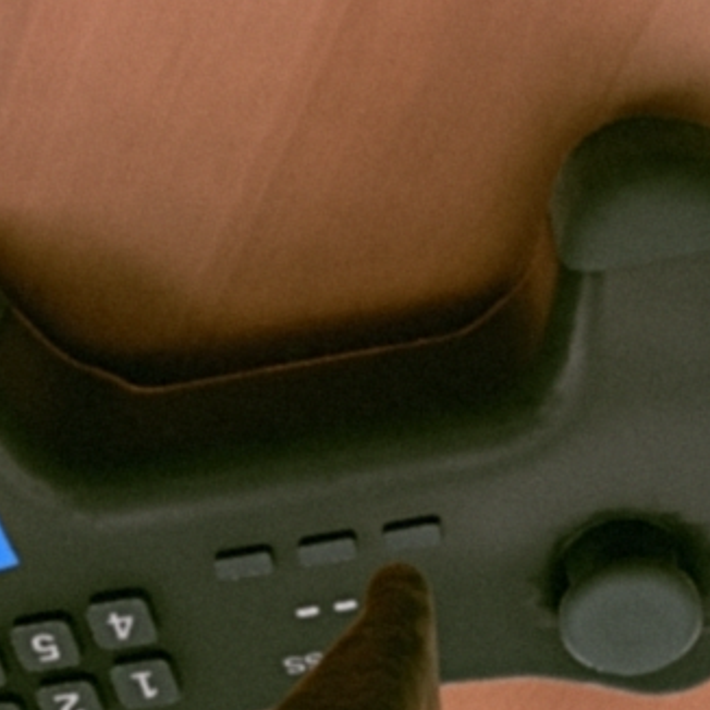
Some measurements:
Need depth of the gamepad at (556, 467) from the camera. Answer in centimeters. 21.2 cm.
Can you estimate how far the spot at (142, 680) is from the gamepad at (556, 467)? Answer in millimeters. 75 mm.
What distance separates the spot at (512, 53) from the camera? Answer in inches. 8.6 in.
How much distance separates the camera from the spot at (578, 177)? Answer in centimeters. 20.9 cm.
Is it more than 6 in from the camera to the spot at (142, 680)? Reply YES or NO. YES.
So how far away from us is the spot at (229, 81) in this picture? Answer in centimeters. 22.5 cm.
